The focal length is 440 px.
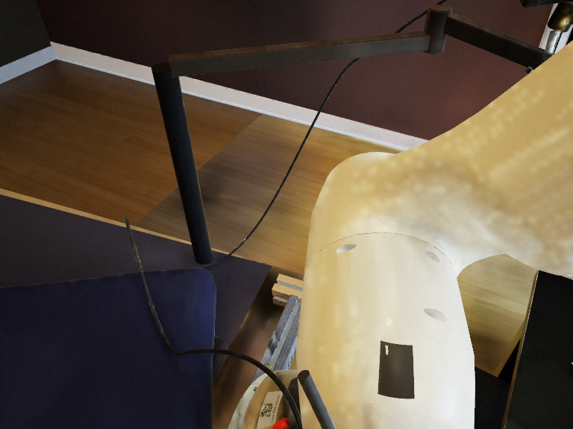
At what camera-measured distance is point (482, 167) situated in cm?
22.5

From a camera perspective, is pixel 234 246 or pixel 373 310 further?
pixel 234 246

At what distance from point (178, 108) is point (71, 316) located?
13.98 inches

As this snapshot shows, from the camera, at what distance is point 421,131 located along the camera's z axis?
8.109 ft

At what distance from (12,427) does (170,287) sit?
26.7 cm

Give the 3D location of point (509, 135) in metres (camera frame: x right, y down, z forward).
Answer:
(0.110, -0.039, 0.218)

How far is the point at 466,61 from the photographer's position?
7.008ft

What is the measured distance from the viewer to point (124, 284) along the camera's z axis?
28.30 inches

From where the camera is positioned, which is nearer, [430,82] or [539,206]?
[539,206]

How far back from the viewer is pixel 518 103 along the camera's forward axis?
22.2cm

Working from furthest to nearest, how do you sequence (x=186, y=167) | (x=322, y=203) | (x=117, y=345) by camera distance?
(x=186, y=167) → (x=117, y=345) → (x=322, y=203)

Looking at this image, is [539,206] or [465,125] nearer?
[539,206]

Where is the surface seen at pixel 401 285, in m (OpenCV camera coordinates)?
(0.067, 0.041, 0.259)

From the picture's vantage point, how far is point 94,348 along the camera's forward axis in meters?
0.632

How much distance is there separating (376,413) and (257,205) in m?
2.009

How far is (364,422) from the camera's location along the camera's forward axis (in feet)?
0.724

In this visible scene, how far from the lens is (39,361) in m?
0.619

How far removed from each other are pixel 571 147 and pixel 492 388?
1.002 m

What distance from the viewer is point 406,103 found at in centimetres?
241.4

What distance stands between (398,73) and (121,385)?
215.4cm

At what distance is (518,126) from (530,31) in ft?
6.906

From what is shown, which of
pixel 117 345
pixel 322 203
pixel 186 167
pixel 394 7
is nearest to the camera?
pixel 322 203

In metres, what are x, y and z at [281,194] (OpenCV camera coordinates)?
(-0.025, -0.101, 2.271)
